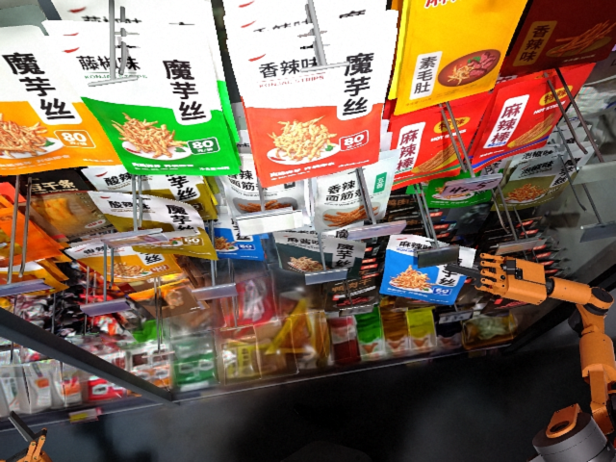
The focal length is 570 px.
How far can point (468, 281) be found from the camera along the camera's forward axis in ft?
4.886

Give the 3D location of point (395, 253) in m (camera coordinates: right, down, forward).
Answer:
(0.185, 0.048, 1.205)

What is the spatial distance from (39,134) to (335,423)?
59.03 inches

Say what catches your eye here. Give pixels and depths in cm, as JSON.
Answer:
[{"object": "large red snack packet", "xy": [316, 136], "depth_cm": 73.1}]

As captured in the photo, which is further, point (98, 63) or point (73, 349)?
point (73, 349)

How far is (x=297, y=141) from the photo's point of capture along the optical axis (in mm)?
738

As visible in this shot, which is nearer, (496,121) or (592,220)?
(496,121)

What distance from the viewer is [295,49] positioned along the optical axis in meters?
0.589

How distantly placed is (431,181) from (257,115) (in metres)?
0.759

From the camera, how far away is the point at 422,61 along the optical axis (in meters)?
0.757

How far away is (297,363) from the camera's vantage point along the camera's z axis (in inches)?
75.30

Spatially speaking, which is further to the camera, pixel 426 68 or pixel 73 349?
pixel 73 349

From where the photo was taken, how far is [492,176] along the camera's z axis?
2.714 feet

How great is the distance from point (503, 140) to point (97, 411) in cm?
153.3

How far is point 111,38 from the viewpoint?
0.544 meters

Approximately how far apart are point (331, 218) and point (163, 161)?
34.8cm

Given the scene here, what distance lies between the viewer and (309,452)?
1566 mm

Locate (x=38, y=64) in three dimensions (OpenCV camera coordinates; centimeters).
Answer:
(-30.8, -19.0, 64.8)
